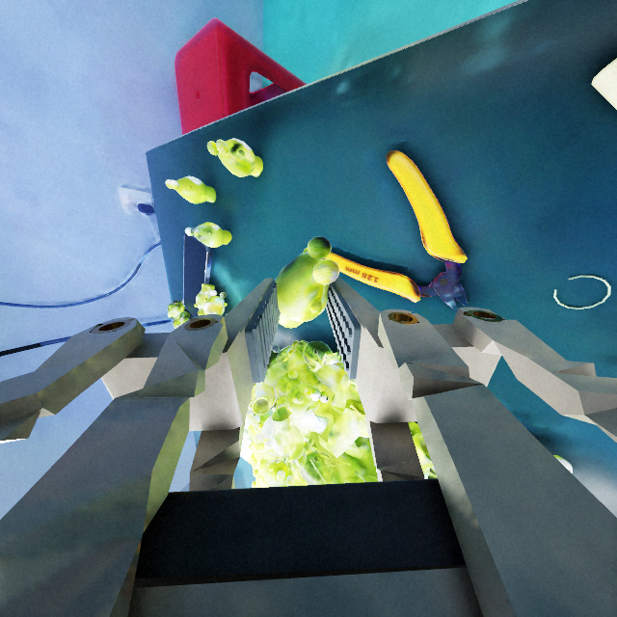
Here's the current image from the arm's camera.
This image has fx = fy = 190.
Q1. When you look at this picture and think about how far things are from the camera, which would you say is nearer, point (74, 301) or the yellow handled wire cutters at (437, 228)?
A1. The yellow handled wire cutters at (437, 228) is the nearer one.

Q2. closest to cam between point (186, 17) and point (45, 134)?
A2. That would be point (45, 134).

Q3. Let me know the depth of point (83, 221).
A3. About 64.3 centimeters from the camera.

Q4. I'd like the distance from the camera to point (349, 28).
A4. The depth is 72.7 centimeters.

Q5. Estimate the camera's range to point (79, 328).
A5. The camera is 70.8 centimeters from point (79, 328).

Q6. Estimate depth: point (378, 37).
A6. 68.5 centimeters from the camera.

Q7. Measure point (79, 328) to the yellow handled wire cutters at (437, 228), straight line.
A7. They're about 112.8 centimeters apart.

